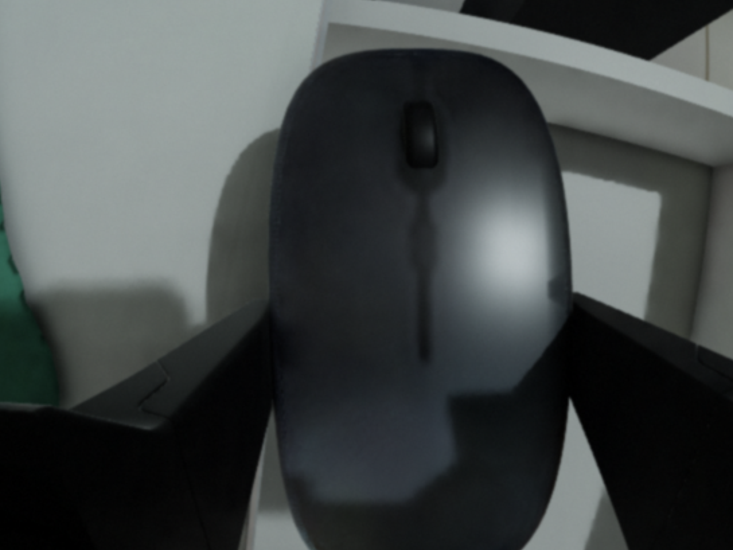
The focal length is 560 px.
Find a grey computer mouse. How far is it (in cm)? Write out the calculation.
Position in the image: (369, 300)
Edges: (268, 315), (572, 315)
Size in pixels = 572 - 268 = 304 px
Actual size ≈ 5.5 cm
Depth = focal length * actual size / size in pixels = 560 * 5.5 / 304 = 10.1 cm
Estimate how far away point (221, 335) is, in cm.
8.8
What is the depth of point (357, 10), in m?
0.19
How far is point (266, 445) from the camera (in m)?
0.30
